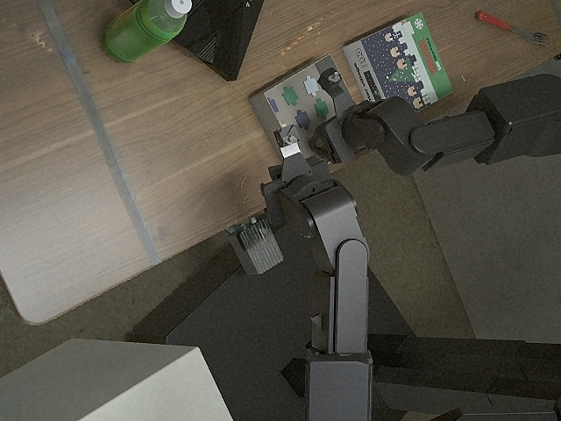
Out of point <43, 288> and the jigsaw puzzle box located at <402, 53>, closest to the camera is point <43, 288>.
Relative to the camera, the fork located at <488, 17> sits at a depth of 1.77 meters.
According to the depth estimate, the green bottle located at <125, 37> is 1.28 meters from the camera.
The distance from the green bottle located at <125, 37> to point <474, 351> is 0.91 meters.
